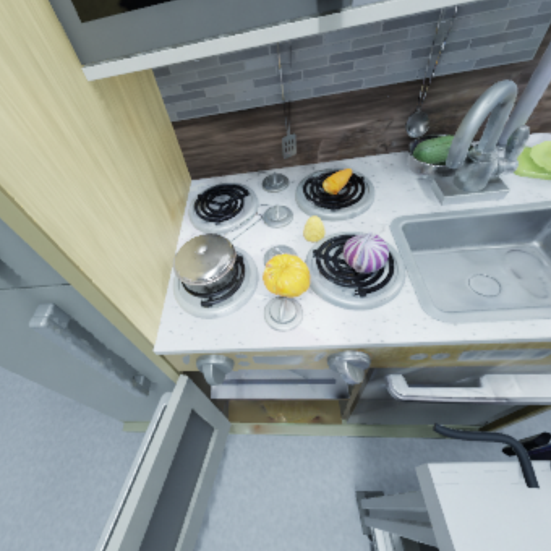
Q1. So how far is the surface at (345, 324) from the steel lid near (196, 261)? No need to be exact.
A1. 21 centimetres

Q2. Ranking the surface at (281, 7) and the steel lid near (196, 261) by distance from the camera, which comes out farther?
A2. The steel lid near (196, 261) is more distant.

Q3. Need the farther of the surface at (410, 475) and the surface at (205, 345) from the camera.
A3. My answer is the surface at (410, 475).

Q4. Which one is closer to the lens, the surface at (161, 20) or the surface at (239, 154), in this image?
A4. The surface at (161, 20) is closest.

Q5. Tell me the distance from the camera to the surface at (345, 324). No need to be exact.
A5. About 41 centimetres from the camera.

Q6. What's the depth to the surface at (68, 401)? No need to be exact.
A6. Estimated at 88 centimetres.

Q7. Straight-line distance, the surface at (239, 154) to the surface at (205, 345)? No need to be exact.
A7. Looks like 38 centimetres.

